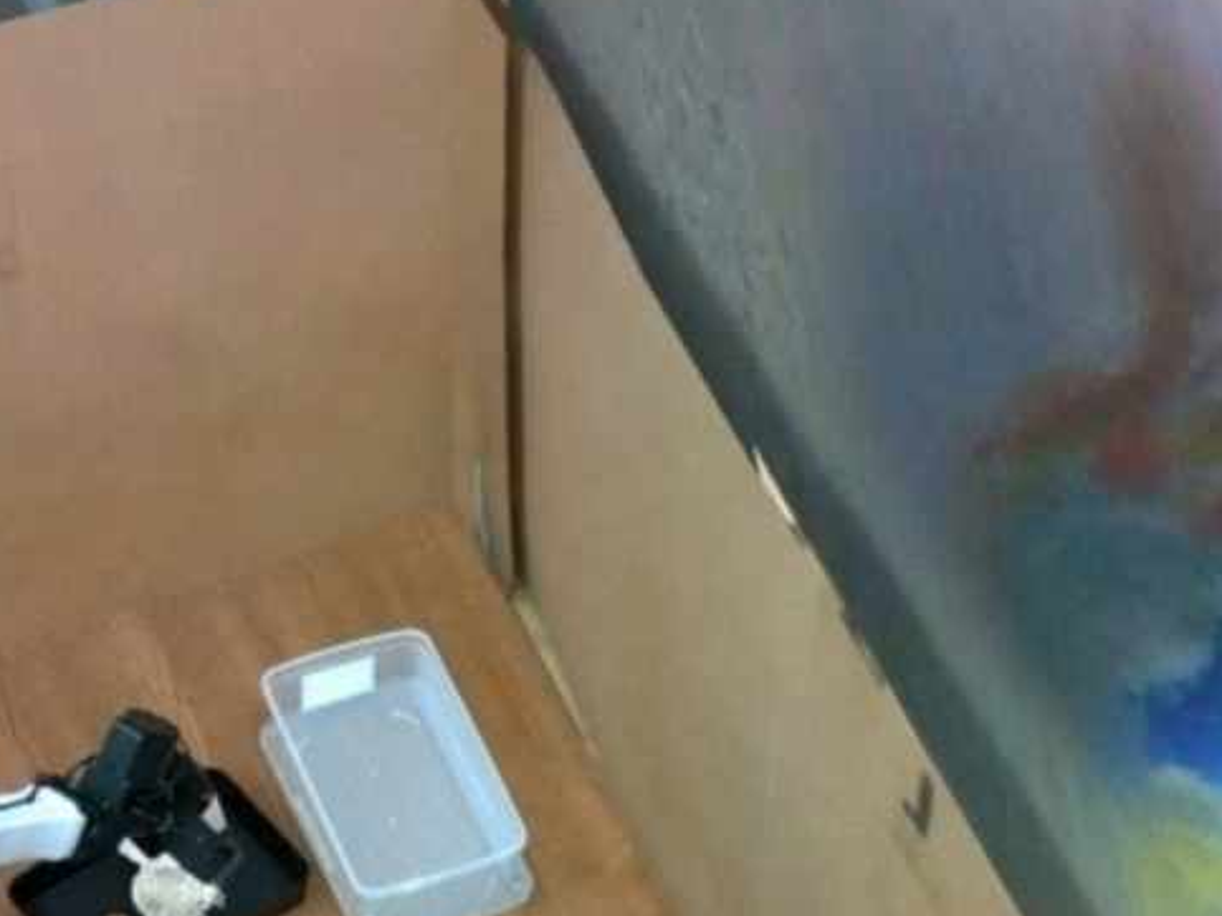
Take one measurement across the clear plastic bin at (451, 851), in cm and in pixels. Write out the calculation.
Actual size ≈ 19.1 cm
Edge pixels: (311, 819), (480, 741)
Apparent size = √((480 − 311)² + (819 − 741)²) = 186 px
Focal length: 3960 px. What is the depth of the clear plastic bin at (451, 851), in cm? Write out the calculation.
Distance from the camera = focal length × actual size / apparent size = 3960 × 19.1 / 186 = 406.6 cm
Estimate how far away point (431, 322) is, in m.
4.148
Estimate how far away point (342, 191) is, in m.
3.940
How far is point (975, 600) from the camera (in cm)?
325.8
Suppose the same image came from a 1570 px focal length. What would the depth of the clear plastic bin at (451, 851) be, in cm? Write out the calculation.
Distance from the camera = focal length × actual size / apparent size = 1570 × 19.1 / 186 = 161.2 cm
